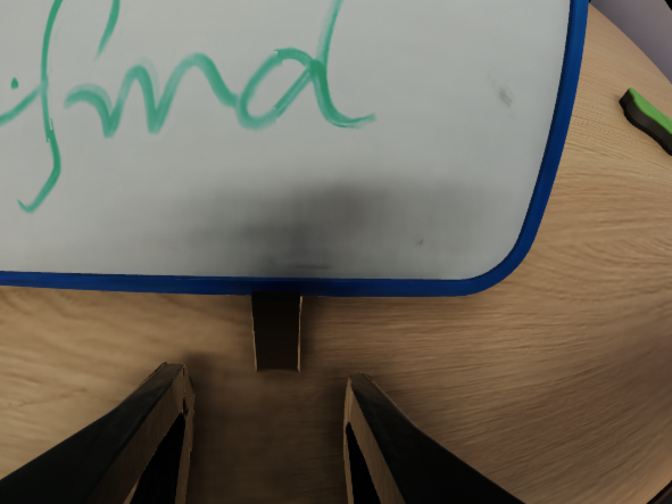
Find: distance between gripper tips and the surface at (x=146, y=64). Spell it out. Three inches
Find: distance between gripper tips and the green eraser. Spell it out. Fourteen inches
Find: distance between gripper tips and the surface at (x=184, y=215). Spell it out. Two inches
